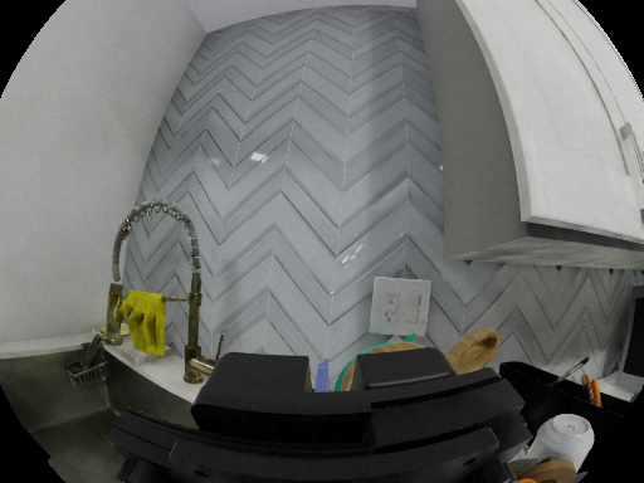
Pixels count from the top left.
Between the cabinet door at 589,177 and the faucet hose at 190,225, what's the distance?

0.678 m.

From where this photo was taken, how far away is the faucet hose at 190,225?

0.481 m.

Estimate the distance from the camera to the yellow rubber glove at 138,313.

0.360 m.

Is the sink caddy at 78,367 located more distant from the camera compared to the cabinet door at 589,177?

Yes.

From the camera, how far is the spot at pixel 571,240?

0.166 m.

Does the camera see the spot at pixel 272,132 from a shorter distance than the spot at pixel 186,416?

No.

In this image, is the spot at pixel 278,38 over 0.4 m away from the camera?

Yes.

